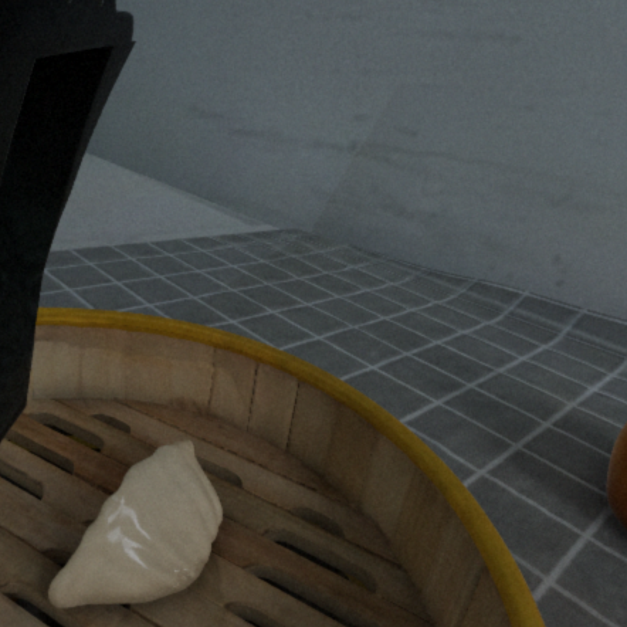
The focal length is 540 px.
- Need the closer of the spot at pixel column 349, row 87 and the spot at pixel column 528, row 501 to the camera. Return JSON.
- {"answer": "spot at pixel column 528, row 501"}
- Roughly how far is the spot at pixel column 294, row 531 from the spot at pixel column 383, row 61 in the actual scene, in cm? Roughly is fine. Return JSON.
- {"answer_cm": 51}
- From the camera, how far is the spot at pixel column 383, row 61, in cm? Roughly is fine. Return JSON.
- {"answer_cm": 56}
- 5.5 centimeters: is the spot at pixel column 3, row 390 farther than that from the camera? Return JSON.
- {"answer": true}
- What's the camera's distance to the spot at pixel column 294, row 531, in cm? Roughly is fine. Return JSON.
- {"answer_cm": 17}
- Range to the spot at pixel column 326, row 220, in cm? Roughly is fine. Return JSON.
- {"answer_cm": 64}
